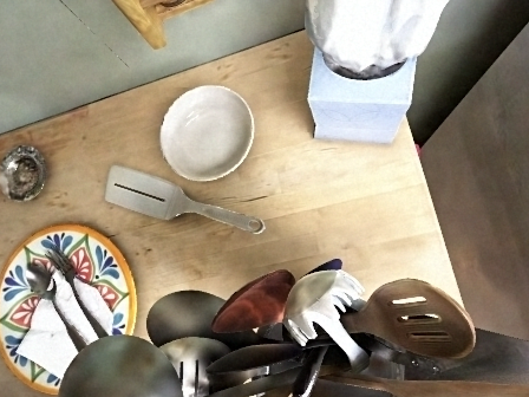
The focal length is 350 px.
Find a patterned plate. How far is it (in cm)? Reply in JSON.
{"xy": [20, 301], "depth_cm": 59.4}
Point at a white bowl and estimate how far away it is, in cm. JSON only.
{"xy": [203, 128], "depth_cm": 55.7}
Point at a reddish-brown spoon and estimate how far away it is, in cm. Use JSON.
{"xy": [258, 303], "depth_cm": 25.7}
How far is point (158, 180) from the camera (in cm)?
56.9
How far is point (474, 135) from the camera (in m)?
0.754
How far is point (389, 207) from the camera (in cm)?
48.6
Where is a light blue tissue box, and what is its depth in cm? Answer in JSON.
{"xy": [366, 110], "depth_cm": 39.7}
